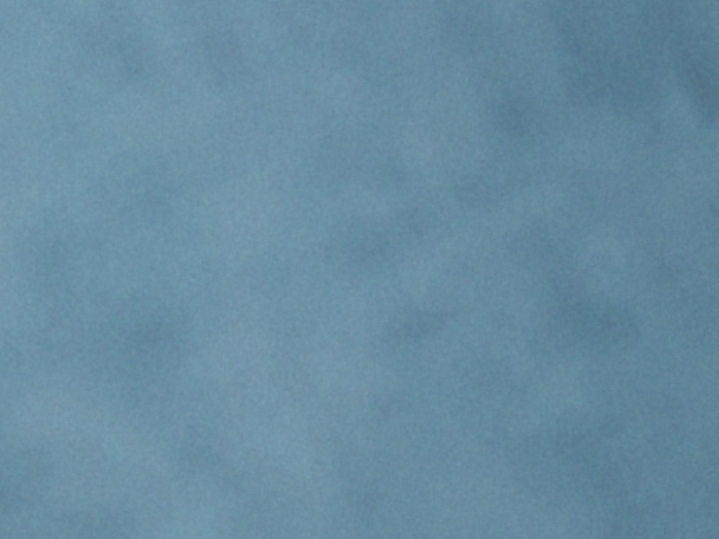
The range from the camera to the surface at (661,281) is 26 cm.
The real-world distance between the surface at (661,281) and the surface at (474,459) is approximately 3 cm.
The photo places the surface at (153,54) at a depth of 26 cm.
The range from the camera to the surface at (474,459) is 26 cm.
The z-distance from the camera to the surface at (299,209) is 26 cm.
The surface at (136,519) is at a depth of 26 cm.
